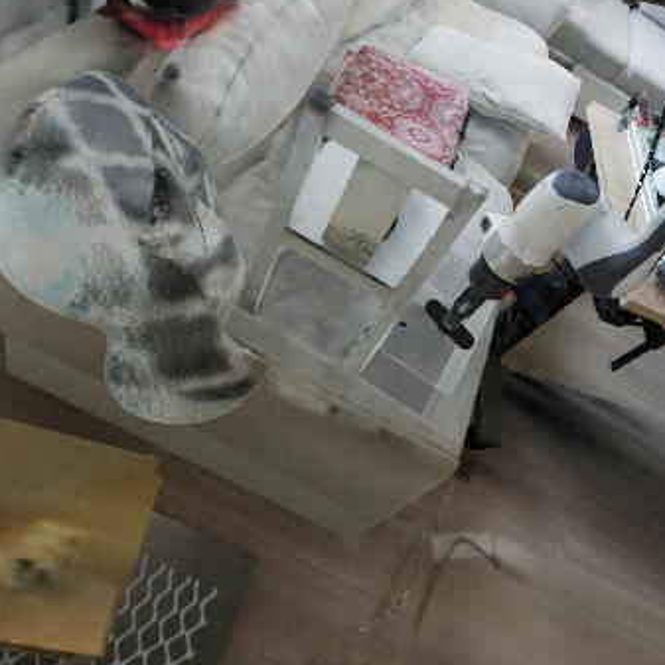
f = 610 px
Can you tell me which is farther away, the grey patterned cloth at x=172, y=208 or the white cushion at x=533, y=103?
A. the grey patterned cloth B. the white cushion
B
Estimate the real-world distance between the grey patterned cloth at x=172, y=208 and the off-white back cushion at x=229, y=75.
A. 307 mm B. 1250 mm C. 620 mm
A
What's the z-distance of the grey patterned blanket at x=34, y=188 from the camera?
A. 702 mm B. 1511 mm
A
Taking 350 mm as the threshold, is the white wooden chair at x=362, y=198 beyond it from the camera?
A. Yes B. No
A
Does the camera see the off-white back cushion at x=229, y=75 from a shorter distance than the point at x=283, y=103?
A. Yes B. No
A
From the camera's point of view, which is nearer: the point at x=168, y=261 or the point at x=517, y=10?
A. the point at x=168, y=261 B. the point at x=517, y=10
A
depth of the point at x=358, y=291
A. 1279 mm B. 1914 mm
A
